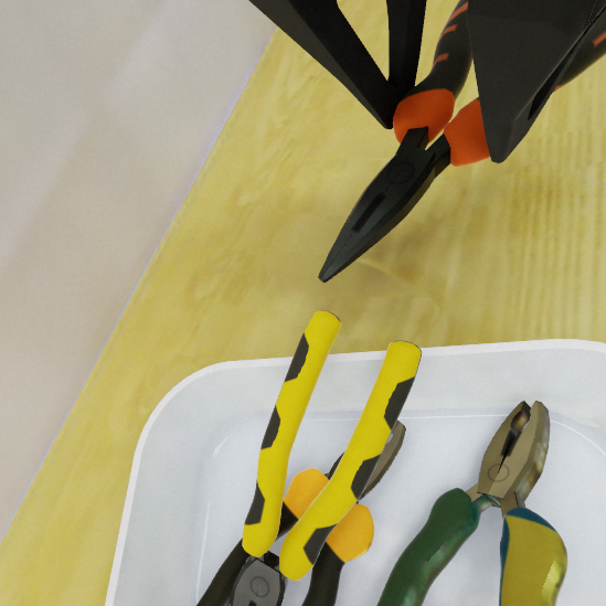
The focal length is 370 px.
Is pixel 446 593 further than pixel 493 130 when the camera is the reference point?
Yes

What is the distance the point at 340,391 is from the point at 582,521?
0.399ft

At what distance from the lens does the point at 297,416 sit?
6.58 inches

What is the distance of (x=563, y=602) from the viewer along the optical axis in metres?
0.162

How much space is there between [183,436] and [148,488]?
0.035 metres

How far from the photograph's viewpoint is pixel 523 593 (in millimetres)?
129

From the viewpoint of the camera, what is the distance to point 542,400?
197 millimetres

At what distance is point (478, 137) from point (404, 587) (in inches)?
7.18

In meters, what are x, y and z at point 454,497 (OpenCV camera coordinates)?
(0.071, 0.094, 0.177)

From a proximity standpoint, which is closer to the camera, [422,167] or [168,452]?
[422,167]

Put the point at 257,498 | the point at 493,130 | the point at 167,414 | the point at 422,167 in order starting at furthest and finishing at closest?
the point at 167,414 > the point at 257,498 > the point at 422,167 > the point at 493,130

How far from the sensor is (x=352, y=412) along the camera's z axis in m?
0.219

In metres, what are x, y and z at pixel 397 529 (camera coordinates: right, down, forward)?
(0.048, 0.117, 0.186)

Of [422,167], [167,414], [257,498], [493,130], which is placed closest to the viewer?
[493,130]

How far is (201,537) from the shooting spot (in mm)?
199

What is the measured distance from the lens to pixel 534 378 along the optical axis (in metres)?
0.184

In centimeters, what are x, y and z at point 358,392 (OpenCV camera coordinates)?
(2.9, 5.1, 20.4)

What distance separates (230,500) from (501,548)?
5.43 inches

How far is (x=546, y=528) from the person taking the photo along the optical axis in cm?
14.5

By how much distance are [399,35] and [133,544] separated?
9.49 inches

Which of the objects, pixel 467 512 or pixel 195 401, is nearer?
pixel 467 512

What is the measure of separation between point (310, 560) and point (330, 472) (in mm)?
44

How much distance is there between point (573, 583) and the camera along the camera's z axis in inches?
6.51
